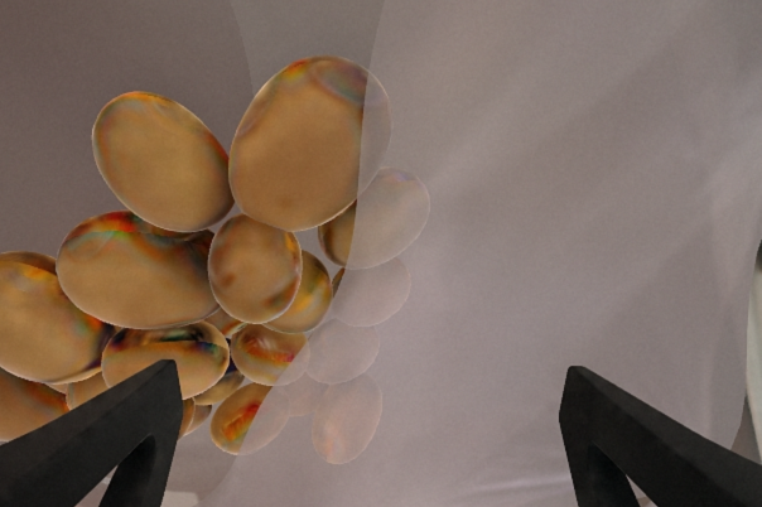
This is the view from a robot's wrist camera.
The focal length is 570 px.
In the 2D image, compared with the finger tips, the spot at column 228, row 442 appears lower.
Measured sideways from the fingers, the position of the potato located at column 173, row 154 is 7 cm to the left.
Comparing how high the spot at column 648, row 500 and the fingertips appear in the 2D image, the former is lower.
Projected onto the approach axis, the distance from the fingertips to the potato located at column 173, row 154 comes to 11 cm.
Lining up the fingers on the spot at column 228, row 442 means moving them 8 cm to the left and 16 cm down.
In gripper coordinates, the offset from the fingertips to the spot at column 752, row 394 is 27 cm to the right, 20 cm down and 23 cm forward.
